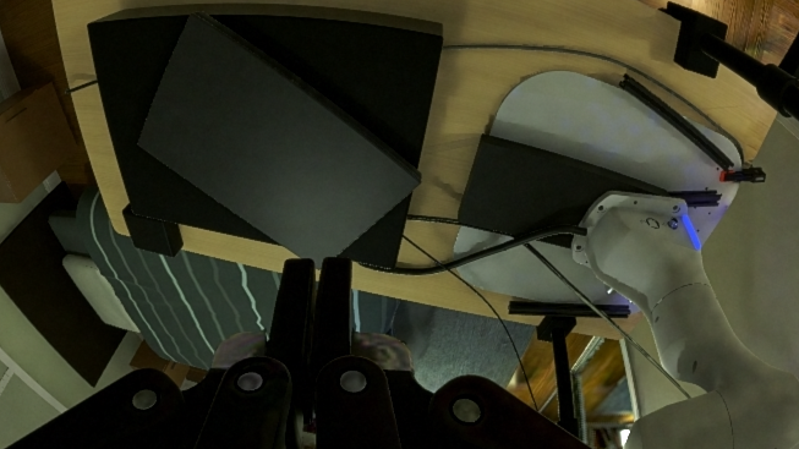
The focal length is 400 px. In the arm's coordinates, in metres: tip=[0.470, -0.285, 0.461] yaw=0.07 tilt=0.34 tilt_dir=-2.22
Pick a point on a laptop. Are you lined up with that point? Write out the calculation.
Laptop: at (316, 178)
Going straight down, the gripper lands at: (419, 10)
Error right in the image ≈ -0.105 m
Error up in the image ≈ -0.197 m
Image right, in the arm's axes = (cos(yaw), sin(yaw)) = (cos(0.07), sin(0.07)) = (0.998, 0.070)
Image up, in the arm's axes = (-sin(yaw), cos(yaw)) = (-0.070, 0.998)
Move = error right × image right + error up × image up = -0.105 × (0.998, 0.070) + (-0.197) × (-0.070, 0.998) = (-0.091, -0.204) m
Goal = tip + move = (0.470, -0.285) + (-0.091, -0.204) = (0.379, -0.489) m
Length of the move = √((-0.091)² + (-0.204)²) = 0.223 m
Lined up (within 0.02 m)? 0.223 ≥ 0.02, so no
